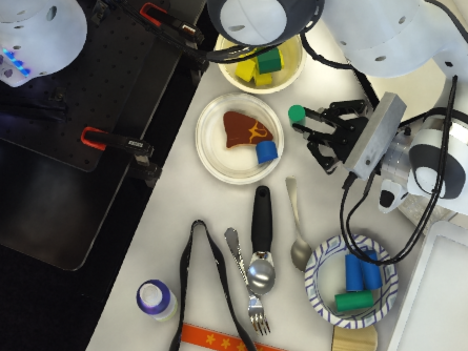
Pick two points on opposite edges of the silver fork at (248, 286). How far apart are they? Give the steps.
Real size ≈ 18.3 cm
Opposite edges: (230, 227), (262, 333)
Size in the image = √((262 − 230)² + (333 − 227)²) = 111 px
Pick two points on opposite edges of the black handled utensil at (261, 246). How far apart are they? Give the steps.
Real size ≈ 18.1 cm
Opposite edges: (261, 186), (261, 295)
Size in the image = 295 − 186 = 109 px
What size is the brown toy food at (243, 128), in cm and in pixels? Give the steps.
Real size ≈ 6.9 cm
Opposite edges: (225, 131), (265, 126)
Size in the image = √((265 − 225)² + (131 − 126)²) = 40 px
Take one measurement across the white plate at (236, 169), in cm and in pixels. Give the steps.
Real size ≈ 16.3 cm
Opposite edges: (218, 97), (259, 179)
Size in the image = √((259 − 218)² + (179 − 97)²) = 92 px
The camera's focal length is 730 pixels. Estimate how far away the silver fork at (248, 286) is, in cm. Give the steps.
Distance = focal length × real size ÷ size in the image = 730 × 18.3 ÷ 111 = 120.4 cm
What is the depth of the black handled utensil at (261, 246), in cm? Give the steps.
Distance = focal length × real size ÷ size in the image = 730 × 18.1 ÷ 109 = 121.2 cm
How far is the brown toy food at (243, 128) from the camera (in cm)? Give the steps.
Distance = focal length × real size ÷ size in the image = 730 × 6.9 ÷ 40 = 125.9 cm
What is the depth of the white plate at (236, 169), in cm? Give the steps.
Distance = focal length × real size ÷ size in the image = 730 × 16.3 ÷ 92 = 129.3 cm
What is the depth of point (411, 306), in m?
1.076
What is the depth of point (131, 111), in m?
1.103
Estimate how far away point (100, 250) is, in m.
1.846
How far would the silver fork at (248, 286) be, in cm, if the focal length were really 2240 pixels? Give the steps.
Distance = focal length × real size ÷ size in the image = 2240 × 18.3 ÷ 111 = 369.3 cm
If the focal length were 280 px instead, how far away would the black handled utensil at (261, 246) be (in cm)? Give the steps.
Distance = focal length × real size ÷ size in the image = 280 × 18.1 ÷ 109 = 46.5 cm
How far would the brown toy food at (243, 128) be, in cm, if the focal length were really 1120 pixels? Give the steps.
Distance = focal length × real size ÷ size in the image = 1120 × 6.9 ÷ 40 = 193.2 cm
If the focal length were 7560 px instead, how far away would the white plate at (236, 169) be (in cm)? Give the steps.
Distance = focal length × real size ÷ size in the image = 7560 × 16.3 ÷ 92 = 1339.4 cm
